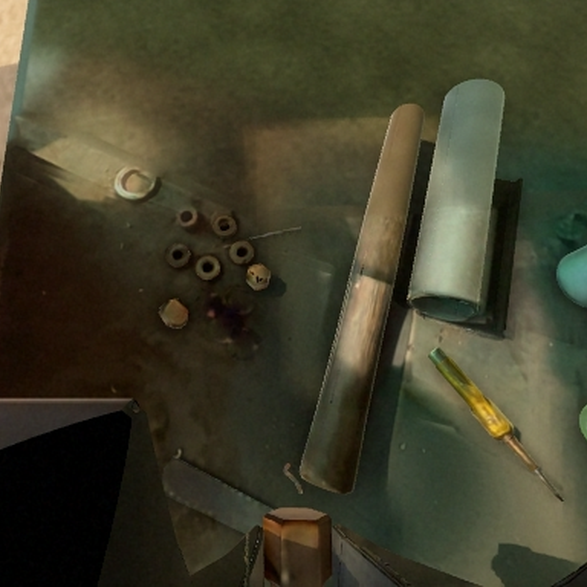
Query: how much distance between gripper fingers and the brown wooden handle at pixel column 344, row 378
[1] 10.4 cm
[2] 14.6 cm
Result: 2
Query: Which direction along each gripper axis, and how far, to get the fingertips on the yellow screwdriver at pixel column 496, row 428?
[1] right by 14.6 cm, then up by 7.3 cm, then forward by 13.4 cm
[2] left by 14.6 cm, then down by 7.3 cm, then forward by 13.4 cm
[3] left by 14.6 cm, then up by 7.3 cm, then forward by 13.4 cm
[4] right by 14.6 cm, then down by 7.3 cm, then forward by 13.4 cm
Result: 4
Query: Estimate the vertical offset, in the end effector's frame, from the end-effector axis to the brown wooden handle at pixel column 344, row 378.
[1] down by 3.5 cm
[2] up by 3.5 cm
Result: 1
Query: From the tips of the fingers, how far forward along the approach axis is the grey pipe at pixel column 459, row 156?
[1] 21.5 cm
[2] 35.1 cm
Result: 1
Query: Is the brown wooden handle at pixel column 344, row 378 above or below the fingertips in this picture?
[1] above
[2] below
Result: 1
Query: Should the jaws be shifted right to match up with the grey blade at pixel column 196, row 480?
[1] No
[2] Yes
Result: 1
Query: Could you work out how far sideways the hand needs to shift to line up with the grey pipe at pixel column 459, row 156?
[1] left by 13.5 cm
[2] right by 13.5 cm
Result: 2
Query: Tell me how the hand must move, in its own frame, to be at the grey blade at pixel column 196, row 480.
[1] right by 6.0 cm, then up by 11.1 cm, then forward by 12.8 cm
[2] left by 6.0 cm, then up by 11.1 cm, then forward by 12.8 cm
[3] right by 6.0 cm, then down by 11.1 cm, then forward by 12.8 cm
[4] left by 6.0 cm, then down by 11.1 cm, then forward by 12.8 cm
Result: 4
